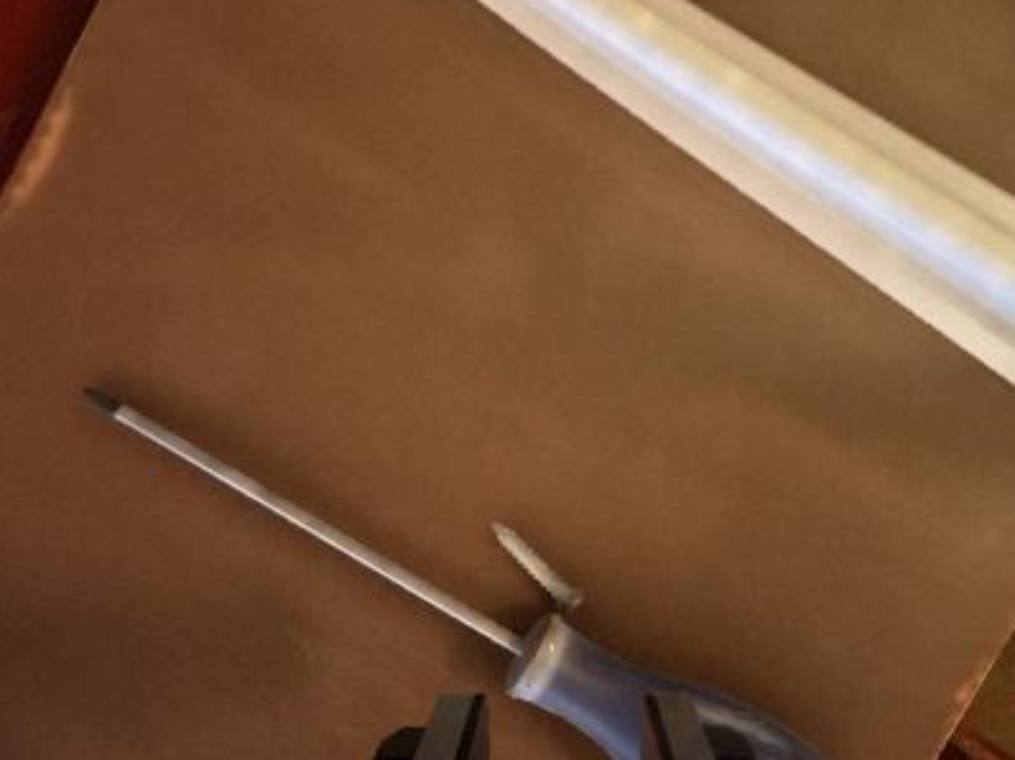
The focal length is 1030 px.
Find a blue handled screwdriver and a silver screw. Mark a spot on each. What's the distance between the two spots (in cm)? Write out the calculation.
Blue handled screwdriver: at (541, 661), depth ≈ 20.4 cm
Silver screw: at (569, 603), depth ≈ 21.6 cm
Difference in the image plane ≈ 1.1 cm
Depth difference = 21.6 - 20.4 = 1.2 cm
Straight-line distance = √(difference in the image plane² + depth difference²) = √(1.1² + 1.2²) = 1.6 cm
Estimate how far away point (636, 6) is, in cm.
20.4
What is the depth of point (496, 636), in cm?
21.1
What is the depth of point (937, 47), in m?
0.217
